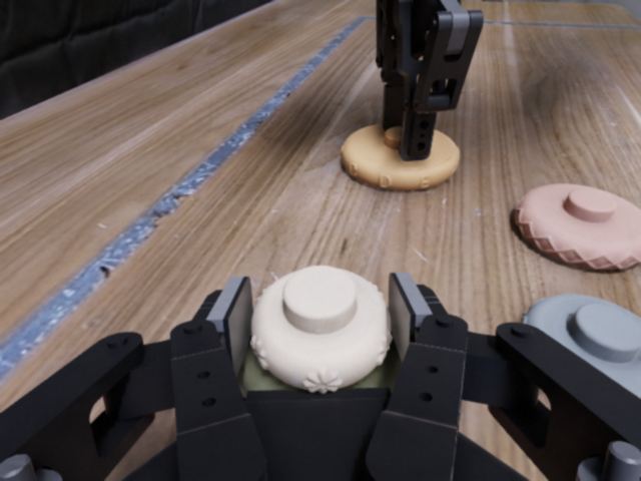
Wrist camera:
Q: whats closer to the camera the small cream ring at column 325, row 341 or the point at column 273, row 250
A: the small cream ring at column 325, row 341
Q: whats closer to the camera the pink ring at column 564, row 231 or the yellow orange ring at column 383, row 168
A: the pink ring
Q: whats closer to the camera the point at column 68, row 134 or the point at column 169, row 59
A: the point at column 68, row 134
Q: whats closer to the camera the point at column 502, row 258 or the point at column 466, row 336
A: the point at column 466, row 336
Q: whats closer to the camera the point at column 427, row 398 or the point at column 257, row 243
A: the point at column 427, row 398
